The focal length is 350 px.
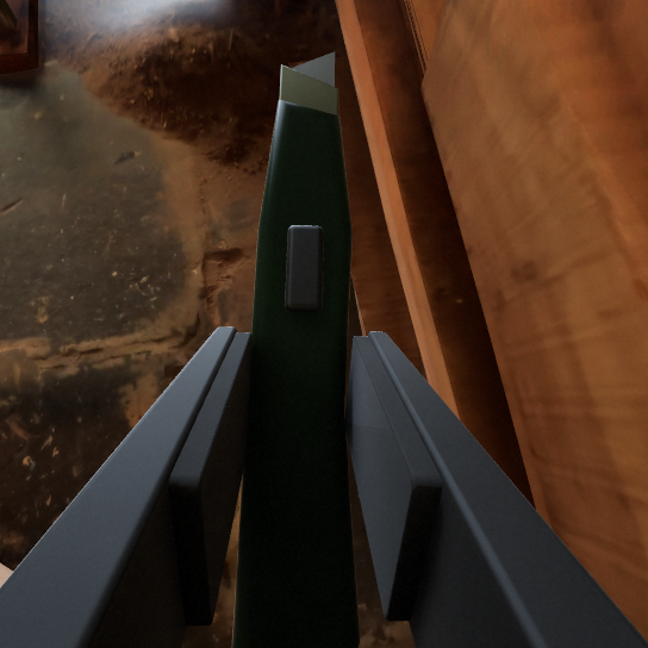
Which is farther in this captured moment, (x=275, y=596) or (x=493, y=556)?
(x=275, y=596)

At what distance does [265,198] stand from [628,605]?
31.2 cm

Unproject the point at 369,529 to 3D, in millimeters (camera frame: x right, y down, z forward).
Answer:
(7, 31, 51)

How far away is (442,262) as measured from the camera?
1.251ft

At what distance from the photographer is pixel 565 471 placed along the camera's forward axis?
0.25 metres

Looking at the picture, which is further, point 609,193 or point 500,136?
point 500,136

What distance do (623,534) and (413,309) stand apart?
11.51 inches

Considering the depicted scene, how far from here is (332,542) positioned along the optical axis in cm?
6.2

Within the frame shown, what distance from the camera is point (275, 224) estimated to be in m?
0.08

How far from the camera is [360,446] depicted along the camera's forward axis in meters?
0.06

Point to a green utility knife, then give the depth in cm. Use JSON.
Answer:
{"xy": [317, 611], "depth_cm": 5.9}

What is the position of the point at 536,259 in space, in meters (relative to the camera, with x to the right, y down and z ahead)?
(0.148, -0.045, 0.251)

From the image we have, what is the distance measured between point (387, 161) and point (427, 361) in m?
0.25

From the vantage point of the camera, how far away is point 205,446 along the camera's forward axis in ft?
0.12

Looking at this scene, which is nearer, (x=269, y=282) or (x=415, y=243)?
(x=269, y=282)

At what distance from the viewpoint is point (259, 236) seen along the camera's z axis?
0.256 ft

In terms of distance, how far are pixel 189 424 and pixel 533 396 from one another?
30.3 centimetres

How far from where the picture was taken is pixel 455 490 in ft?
0.11
